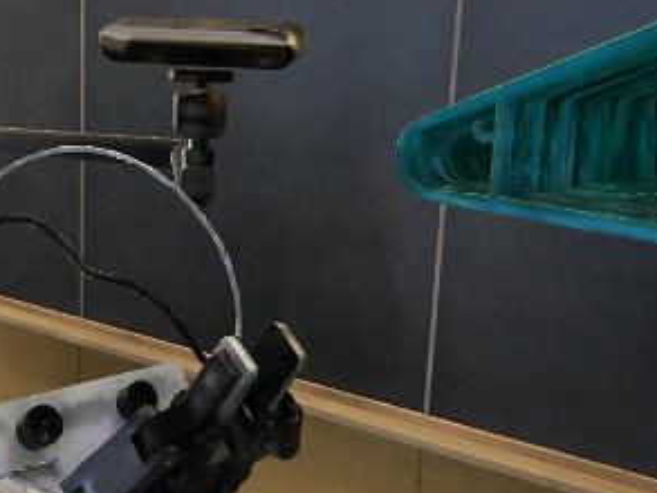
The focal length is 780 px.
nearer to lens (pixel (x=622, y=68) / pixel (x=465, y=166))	pixel (x=622, y=68)
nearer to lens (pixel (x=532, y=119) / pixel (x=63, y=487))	pixel (x=63, y=487)
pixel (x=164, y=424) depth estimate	13.1 in
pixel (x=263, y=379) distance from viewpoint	13.8 in
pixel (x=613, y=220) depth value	14.4 in
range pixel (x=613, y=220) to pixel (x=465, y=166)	5.0 in
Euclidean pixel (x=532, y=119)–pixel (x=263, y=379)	7.7 in
